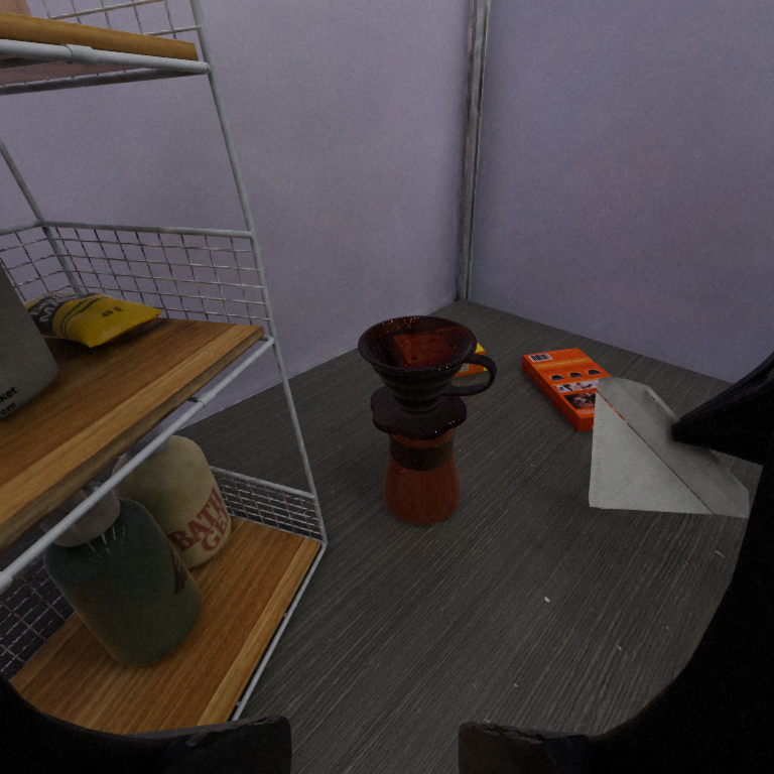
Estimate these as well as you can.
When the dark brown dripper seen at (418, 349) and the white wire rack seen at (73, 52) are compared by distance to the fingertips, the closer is the white wire rack.
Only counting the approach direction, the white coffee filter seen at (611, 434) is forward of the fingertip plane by 266 millimetres.
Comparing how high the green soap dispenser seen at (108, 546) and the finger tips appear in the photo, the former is higher.
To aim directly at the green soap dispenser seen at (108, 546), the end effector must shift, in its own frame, down.
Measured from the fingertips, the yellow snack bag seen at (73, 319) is 287 millimetres away.
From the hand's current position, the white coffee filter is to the right.
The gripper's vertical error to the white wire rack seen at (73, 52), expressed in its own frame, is 193 millimetres up.
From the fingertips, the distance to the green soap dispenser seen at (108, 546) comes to 258 millimetres.
